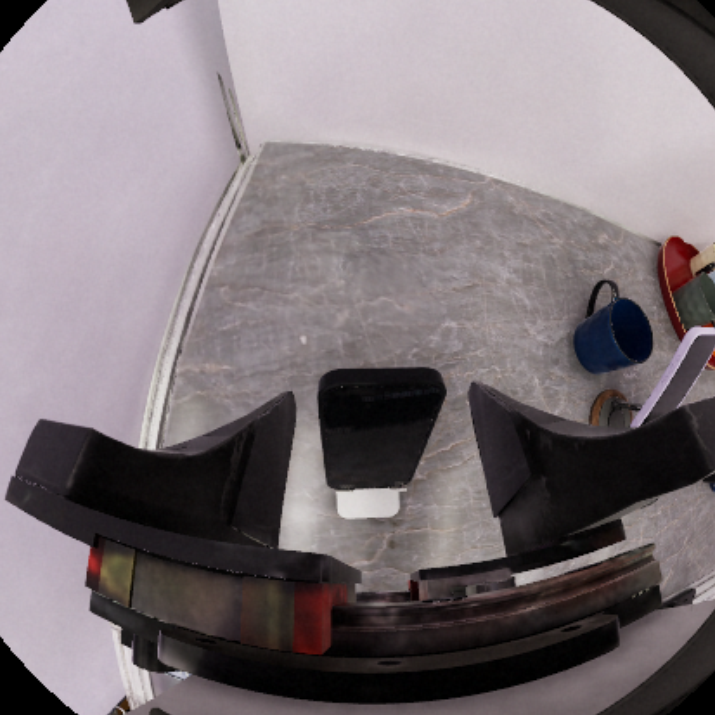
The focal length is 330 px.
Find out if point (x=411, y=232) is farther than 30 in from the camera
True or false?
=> false
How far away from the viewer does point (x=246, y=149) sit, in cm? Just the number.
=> 48.3
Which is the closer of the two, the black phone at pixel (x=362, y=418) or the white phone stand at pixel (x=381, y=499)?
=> black phone
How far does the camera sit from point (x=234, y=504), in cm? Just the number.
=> 8.4
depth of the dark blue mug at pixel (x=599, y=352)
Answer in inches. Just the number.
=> 12.9
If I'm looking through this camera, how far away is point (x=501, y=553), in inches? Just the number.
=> 12.5
